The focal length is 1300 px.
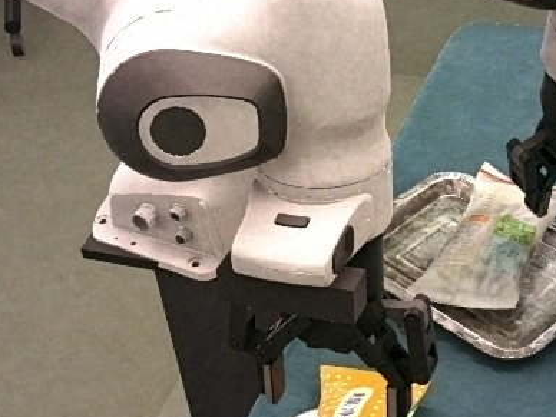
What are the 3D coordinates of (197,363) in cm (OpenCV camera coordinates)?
(-8.9, 17.1, 144.4)

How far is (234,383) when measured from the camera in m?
1.44

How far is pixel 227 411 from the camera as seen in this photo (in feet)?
4.86

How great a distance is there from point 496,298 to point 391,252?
14.4 centimetres

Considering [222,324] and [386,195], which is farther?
[222,324]

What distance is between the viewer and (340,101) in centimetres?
76.7

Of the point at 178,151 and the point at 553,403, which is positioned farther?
the point at 553,403

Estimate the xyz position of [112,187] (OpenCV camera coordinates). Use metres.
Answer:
(-0.170, -0.022, 1.351)

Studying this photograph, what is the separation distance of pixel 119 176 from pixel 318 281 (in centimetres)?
60.8

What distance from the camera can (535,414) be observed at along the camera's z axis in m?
1.13

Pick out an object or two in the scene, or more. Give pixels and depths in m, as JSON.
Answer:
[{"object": "white snack bag", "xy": [477, 261], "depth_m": 1.235}]

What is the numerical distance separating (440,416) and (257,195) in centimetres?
40.7

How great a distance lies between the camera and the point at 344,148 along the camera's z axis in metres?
0.79

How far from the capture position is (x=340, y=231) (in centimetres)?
78.5

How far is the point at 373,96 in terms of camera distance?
2.555 ft

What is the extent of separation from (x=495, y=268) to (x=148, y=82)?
56.7 cm

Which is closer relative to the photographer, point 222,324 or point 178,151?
point 178,151

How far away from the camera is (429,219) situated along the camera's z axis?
1346 millimetres
